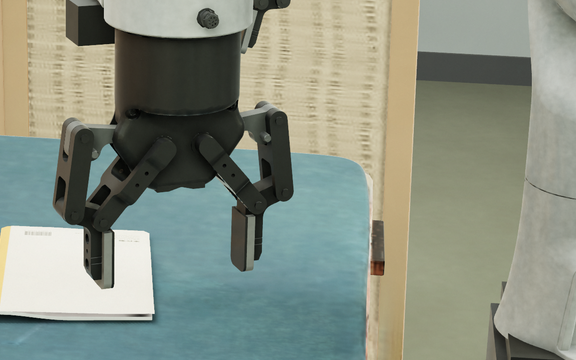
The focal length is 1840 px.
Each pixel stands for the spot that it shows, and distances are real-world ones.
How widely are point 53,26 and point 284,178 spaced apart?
1234 mm

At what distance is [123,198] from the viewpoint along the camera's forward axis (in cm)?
109.4

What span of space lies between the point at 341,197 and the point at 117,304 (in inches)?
15.62

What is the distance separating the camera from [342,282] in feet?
5.750

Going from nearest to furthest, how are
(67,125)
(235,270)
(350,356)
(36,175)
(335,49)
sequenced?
(67,125) < (350,356) < (235,270) < (36,175) < (335,49)

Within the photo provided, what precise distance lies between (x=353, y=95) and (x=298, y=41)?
95 millimetres

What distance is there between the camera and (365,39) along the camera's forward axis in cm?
226.0

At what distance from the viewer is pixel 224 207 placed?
1.933 metres

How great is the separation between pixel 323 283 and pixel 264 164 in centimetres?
60.8

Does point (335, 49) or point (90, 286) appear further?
point (335, 49)

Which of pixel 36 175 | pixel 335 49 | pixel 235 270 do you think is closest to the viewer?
pixel 235 270

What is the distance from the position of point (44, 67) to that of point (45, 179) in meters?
0.379

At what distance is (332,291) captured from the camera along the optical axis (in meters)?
1.731

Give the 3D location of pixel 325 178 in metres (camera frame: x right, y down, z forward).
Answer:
(0.042, -0.001, 2.035)

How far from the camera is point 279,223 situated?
1.896m

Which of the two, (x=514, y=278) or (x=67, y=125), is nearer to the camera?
(x=67, y=125)

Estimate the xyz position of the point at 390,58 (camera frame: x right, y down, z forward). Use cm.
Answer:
(12.6, -14.9, 225.9)

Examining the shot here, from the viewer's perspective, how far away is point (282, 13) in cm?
226.8

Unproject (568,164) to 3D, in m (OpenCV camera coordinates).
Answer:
(0.236, -0.013, 1.550)

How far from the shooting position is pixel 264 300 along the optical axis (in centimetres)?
170.4

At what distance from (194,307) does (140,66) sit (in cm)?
64.2

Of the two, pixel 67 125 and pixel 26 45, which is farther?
pixel 26 45

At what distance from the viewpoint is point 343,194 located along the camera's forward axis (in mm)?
1989
